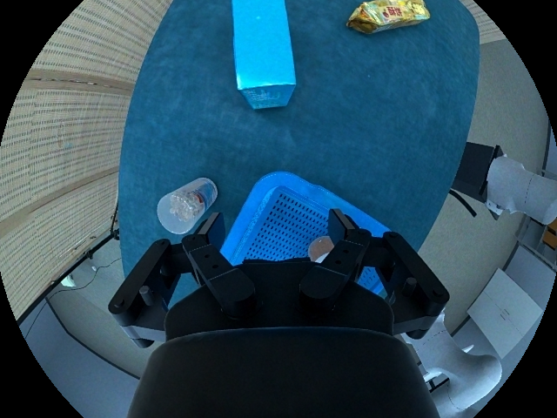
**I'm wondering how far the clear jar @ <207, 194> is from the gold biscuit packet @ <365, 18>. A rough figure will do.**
15 in

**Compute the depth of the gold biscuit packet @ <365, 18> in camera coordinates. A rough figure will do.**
7 in

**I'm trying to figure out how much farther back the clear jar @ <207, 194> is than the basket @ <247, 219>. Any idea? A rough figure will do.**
2 in

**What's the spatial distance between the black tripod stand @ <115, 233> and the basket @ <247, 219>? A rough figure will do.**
37 in

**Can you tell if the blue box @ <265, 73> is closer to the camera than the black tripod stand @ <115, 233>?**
Yes

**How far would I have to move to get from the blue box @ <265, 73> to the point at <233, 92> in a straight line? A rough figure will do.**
6 in

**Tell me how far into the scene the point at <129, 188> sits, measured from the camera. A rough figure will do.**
13 in

